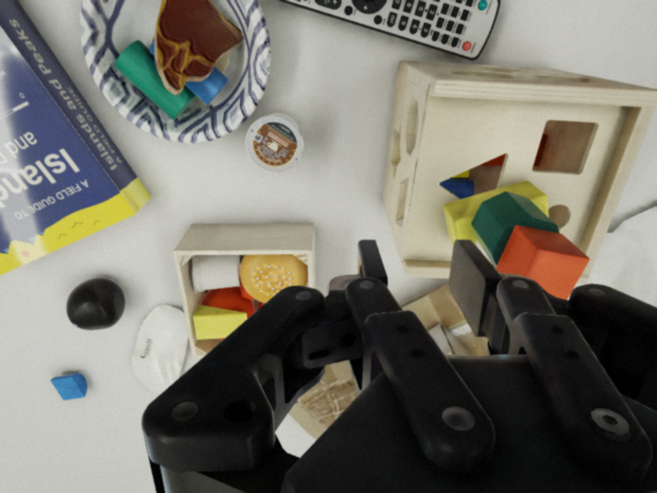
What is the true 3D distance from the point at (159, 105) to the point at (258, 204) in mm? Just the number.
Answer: 131
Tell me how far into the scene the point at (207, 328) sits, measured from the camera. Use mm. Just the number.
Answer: 440
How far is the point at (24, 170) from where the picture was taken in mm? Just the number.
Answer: 374
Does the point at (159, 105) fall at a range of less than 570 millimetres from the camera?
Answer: Yes
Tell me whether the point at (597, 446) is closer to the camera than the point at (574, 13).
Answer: Yes
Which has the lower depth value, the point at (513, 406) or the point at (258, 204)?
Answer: point at (513, 406)
